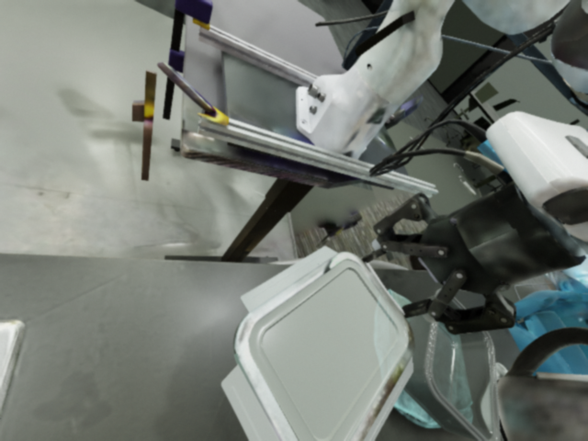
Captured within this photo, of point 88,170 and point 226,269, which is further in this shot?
point 88,170

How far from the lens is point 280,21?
80.7 cm

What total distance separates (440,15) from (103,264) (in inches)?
19.86

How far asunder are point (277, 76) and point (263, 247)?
0.982 meters

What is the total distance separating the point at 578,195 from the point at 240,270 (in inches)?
12.47

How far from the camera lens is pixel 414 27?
332mm

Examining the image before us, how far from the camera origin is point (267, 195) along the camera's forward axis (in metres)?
0.782

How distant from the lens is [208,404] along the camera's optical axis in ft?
0.820

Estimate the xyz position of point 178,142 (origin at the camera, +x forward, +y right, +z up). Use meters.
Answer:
(1.408, -0.663, 0.446)

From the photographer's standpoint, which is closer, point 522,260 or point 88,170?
point 522,260

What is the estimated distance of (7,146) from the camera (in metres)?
1.027

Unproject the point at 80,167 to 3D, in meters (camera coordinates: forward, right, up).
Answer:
(1.128, -0.984, 0.243)

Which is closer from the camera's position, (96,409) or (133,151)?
(96,409)

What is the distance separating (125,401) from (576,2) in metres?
0.466

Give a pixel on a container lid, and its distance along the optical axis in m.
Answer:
[338, 360], 0.220 m

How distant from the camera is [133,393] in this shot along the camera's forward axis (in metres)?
0.227

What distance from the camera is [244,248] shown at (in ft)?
3.371

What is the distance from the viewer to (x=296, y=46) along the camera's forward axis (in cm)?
77.1
